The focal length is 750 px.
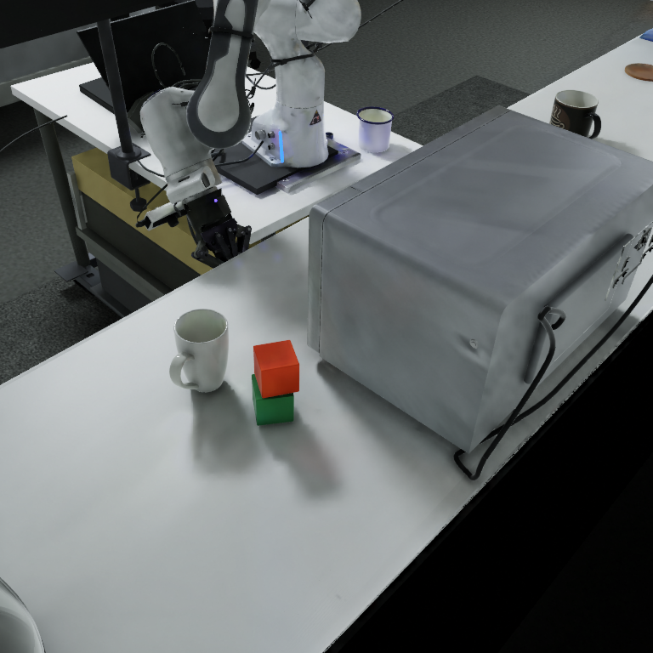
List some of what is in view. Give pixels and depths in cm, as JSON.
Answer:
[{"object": "green block", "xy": [273, 405], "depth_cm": 97.2}, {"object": "white cup", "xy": [195, 360], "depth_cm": 97.7}, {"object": "white mug", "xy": [377, 141], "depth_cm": 187.0}, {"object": "red block", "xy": [269, 377], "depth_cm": 94.0}]

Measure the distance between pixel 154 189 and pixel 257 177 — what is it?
0.470 meters

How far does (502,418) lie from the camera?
98.0 centimetres

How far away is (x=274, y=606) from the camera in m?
0.801

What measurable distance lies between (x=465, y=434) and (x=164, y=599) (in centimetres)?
39.9

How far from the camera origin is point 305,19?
1.561m

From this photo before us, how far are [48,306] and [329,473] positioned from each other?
1.885m

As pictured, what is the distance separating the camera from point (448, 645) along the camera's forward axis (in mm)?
1203

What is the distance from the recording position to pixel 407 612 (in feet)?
2.966

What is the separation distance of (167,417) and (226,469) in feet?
0.401

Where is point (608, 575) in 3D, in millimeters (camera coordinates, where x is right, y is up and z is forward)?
(693, -611, 1848)

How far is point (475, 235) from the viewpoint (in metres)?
0.892

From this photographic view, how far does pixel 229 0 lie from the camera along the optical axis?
1.164 meters

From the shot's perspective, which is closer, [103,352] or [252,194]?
[103,352]

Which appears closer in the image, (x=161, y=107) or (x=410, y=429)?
(x=410, y=429)

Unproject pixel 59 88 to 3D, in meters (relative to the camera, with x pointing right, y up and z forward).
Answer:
(-0.747, 0.664, 2.100)

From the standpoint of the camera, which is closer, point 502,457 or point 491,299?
point 491,299

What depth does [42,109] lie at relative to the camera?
202.4 cm
